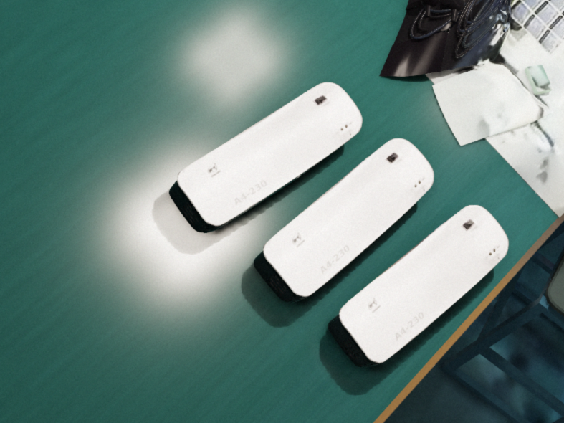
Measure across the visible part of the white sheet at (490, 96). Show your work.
Physical size: about 14.1 cm
Edge pixels: (478, 67), (505, 131)
Apparent size = sqrt((505 - 478)^2 + (131 - 67)^2) = 69 px
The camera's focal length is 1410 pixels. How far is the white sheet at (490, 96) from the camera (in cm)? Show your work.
Depth = focal length * physical size / apparent size = 1410 * 14.1 / 69 = 288.1 cm
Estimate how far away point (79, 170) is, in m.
2.30
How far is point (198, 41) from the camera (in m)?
2.53
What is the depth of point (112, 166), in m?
2.33
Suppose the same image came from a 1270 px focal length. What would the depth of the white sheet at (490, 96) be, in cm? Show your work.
Depth = focal length * physical size / apparent size = 1270 * 14.1 / 69 = 259.5 cm
